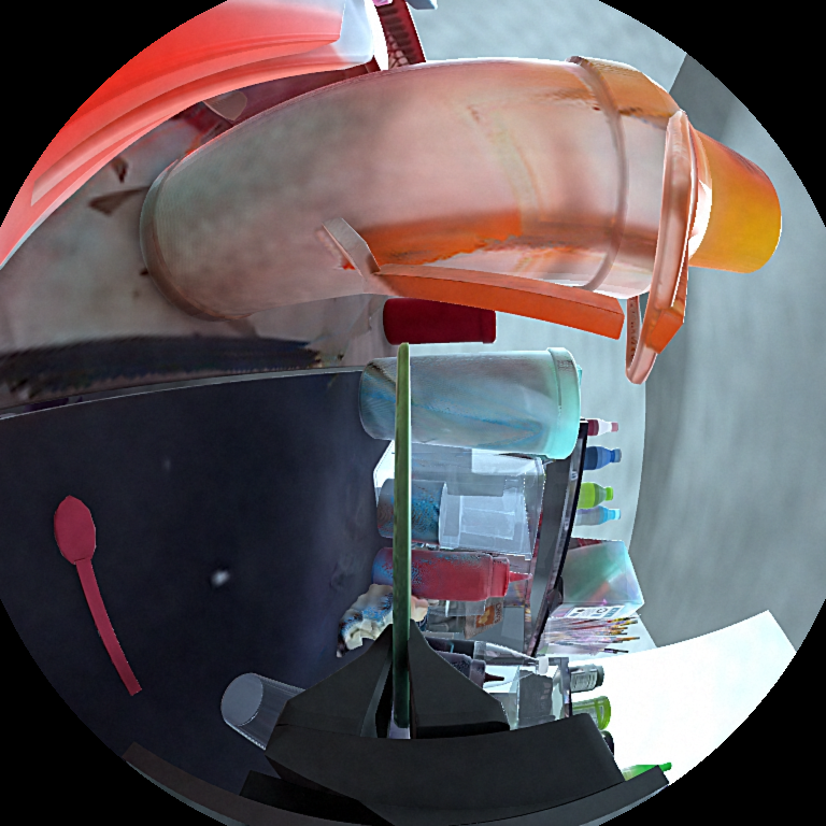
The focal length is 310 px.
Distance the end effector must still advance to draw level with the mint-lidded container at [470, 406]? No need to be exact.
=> 0.18 m.
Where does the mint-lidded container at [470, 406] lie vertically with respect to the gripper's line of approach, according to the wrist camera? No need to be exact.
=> Up by 0.10 m.
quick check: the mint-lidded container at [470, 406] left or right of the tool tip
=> Right.
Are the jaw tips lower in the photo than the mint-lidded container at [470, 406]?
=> Yes.
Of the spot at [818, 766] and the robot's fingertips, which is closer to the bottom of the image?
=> The spot at [818, 766].
